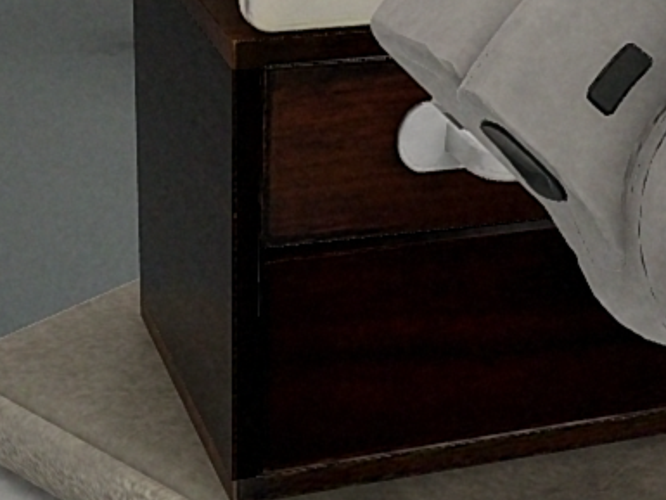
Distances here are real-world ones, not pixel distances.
Estimate the distance that separates the spot at (225, 462) and the spot at (661, 397).
I get 204mm.
Taking depth into account, what's the distance between the spot at (194, 312) and the spot at (362, 480)?
Around 105mm, point to point.
Estimate the true distance between the spot at (320, 80) and the spot at (210, 153).
66mm
Guess how far the spot at (661, 397) is from the lens.
It's about 854mm away.
What distance is the spot at (336, 139) from the camera at?
The spot at (336, 139) sits about 744mm away.
